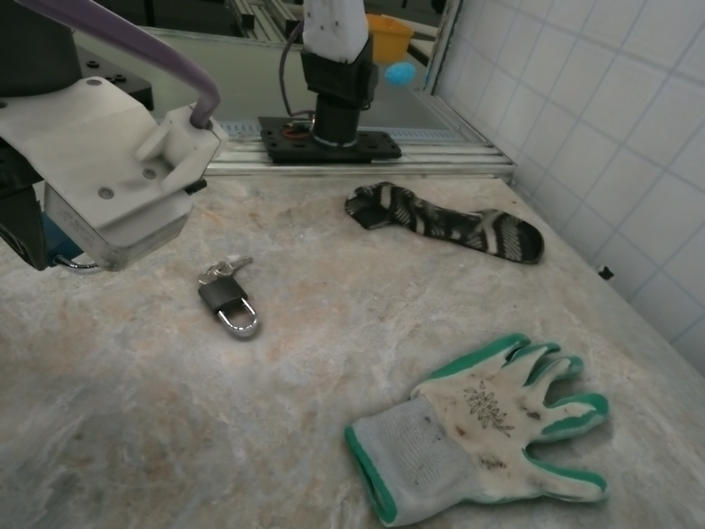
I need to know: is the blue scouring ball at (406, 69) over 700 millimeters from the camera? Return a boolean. true
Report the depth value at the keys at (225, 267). Roughly 368 millimeters from the viewpoint.
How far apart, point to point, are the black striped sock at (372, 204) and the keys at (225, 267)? Straight line: 191 millimeters.
